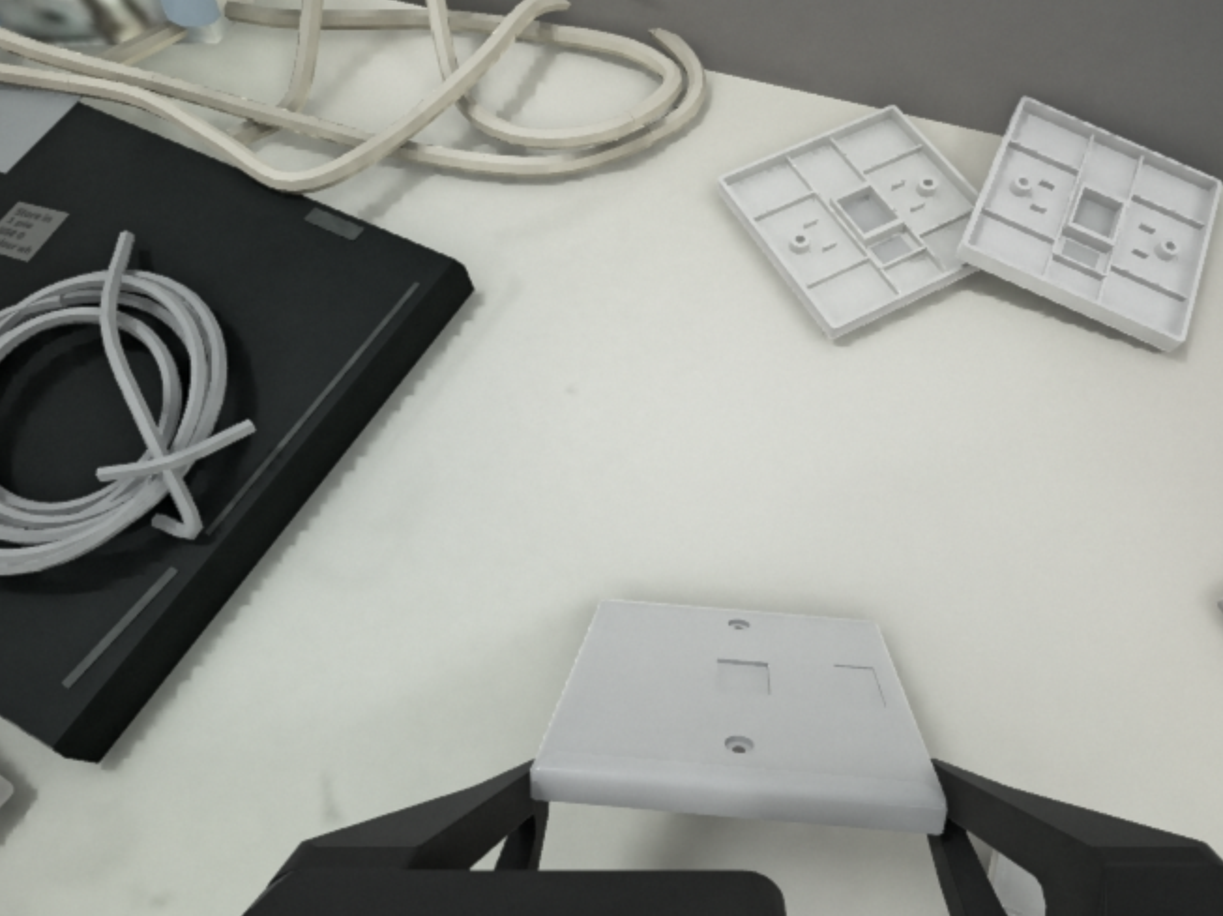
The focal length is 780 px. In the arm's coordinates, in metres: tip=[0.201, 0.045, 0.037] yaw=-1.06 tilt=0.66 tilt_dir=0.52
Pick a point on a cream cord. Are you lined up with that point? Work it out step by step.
Cream cord: at (132, 88)
Spot straight below the gripper: (730, 798)
Error right in the picture ≈ -0.244 m
Error up in the picture ≈ 0.276 m
Picture right, in the arm's axes = (cos(yaw), sin(yaw)) = (cos(-1.06), sin(-1.06)) = (0.489, -0.872)
Picture up, in the arm's axes = (-sin(yaw), cos(yaw)) = (0.872, 0.489)
Move = error right · picture right + error up · picture up = -0.244 · (0.489, -0.872) + 0.276 · (0.872, 0.489) = (0.121, 0.348) m
Target = tip + move = (0.201, 0.045) + (0.121, 0.348) = (0.322, 0.393) m
Distance to move = √(0.121² + 0.348²) = 0.368 m
Lined up (within 0.02 m)? 0.368 ≥ 0.02, so no
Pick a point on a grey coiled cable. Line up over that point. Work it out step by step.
Grey coiled cable: at (103, 516)
Spot straight below the gripper: (730, 798)
Error right in the picture ≈ -0.187 m
Error up in the picture ≈ 0.078 m
Picture right, in the arm's axes = (cos(yaw), sin(yaw)) = (cos(-1.06), sin(-1.06)) = (0.489, -0.872)
Picture up, in the arm's axes = (-sin(yaw), cos(yaw)) = (0.872, 0.489)
Move = error right · picture right + error up · picture up = -0.187 · (0.489, -0.872) + 0.078 · (0.872, 0.489) = (-0.023, 0.201) m
Target = tip + move = (0.201, 0.045) + (-0.023, 0.201) = (0.178, 0.246) m
Distance to move = √((-0.023)² + 0.201²) = 0.202 m
Lined up to begin with (within 0.02 m)? 0.202 ≥ 0.02, so no
